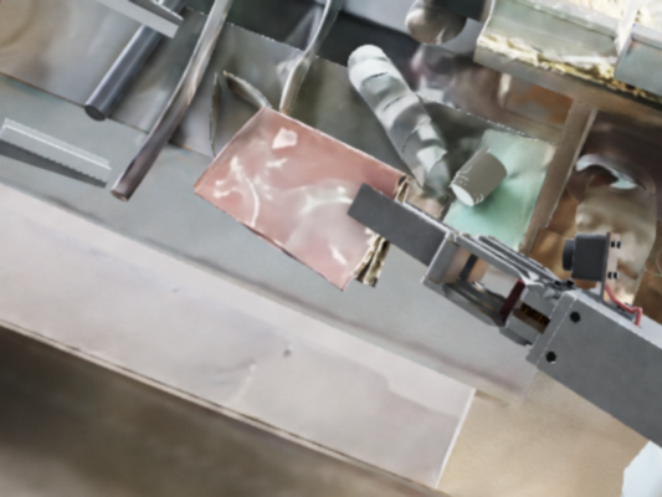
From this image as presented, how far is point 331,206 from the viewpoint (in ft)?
1.810

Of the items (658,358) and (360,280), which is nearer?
(658,358)

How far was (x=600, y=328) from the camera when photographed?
0.444m

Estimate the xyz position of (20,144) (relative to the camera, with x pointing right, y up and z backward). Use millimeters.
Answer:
(-170, 57, -515)

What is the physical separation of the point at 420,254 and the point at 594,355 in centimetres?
11.2

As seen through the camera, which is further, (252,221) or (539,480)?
(539,480)

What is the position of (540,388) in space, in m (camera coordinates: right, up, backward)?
(0.227, -0.151, -1.010)

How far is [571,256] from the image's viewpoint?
1.583ft

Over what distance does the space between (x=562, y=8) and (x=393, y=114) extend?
0.962ft

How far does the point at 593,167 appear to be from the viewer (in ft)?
2.333

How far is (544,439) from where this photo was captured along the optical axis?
3.715 ft

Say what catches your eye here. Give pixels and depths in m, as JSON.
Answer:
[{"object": "long bent rod", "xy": [126, 189], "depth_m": 0.852}, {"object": "dark straight rod", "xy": [113, 88], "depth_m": 0.897}, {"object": "small grey cylinder", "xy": [486, 178], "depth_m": 0.809}, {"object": "reddish rectangular slab", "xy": [294, 167], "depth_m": 0.562}, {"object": "silvery grey roll", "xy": [404, 122], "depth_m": 0.859}]

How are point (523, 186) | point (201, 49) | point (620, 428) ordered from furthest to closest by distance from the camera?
point (620, 428), point (201, 49), point (523, 186)

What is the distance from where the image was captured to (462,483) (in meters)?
1.445

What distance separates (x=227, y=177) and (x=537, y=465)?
2.604ft

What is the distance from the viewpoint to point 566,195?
76.1 cm

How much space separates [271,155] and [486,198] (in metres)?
0.316

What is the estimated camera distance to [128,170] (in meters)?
0.858
